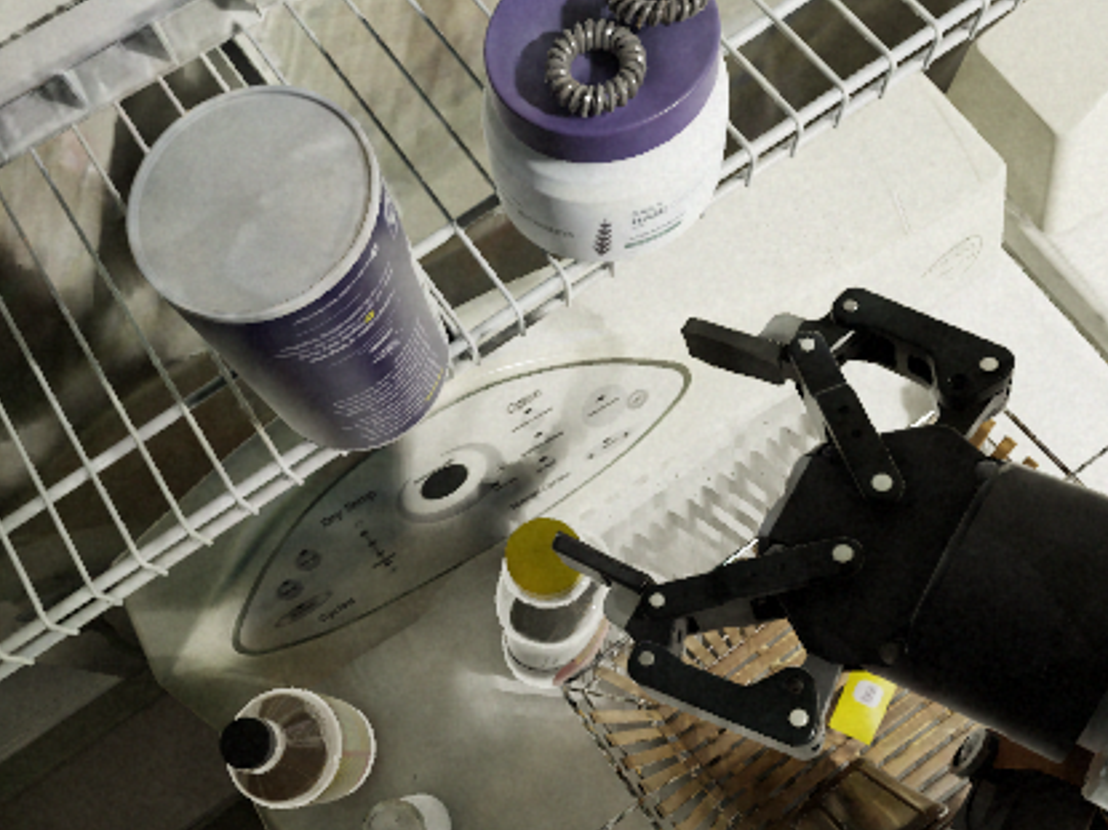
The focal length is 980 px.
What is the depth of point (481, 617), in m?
0.72
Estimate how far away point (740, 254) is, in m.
0.67
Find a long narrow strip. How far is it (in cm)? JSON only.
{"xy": [36, 68], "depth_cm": 48.1}
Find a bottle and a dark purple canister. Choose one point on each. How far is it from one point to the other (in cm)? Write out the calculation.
Bottle: pixel (316, 748), depth: about 57.8 cm
Dark purple canister: pixel (311, 209), depth: about 31.3 cm
Gap across the image: about 24.3 cm
Depth gap = 57.8 - 31.3 = 26.5 cm
Total distance = sqrt(gap across the image^2 + depth gap^2) = sqrt(24.3^2 + 26.5^2) = 36.0 cm
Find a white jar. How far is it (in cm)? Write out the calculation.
Location: (642, 222)
Edges: (494, 177), (723, 153)
Size in the image = sqrt((723 - 494)^2 + (177 - 153)^2) = 230 px
True size: about 9.3 cm
Distance = focal length * true size / size in the image = 980 * 9.3 / 230 = 39.6 cm
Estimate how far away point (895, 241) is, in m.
0.67
